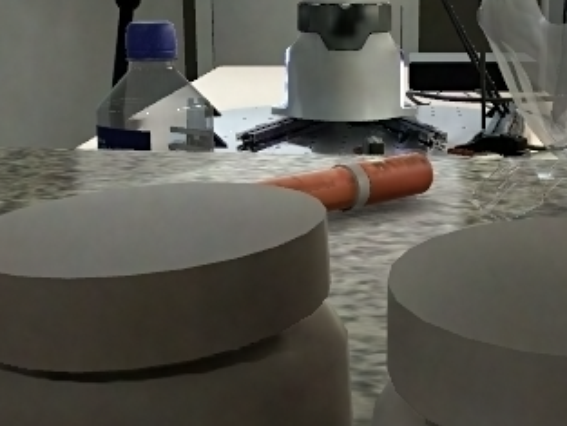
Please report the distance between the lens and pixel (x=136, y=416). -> 10.9 cm
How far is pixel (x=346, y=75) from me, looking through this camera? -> 122.6 cm
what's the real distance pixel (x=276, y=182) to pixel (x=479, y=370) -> 29.2 cm
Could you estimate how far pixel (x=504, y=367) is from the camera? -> 8.8 cm
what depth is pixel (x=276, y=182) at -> 38.1 cm
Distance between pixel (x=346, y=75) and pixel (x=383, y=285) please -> 93.2 cm
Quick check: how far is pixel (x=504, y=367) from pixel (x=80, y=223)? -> 6.4 cm
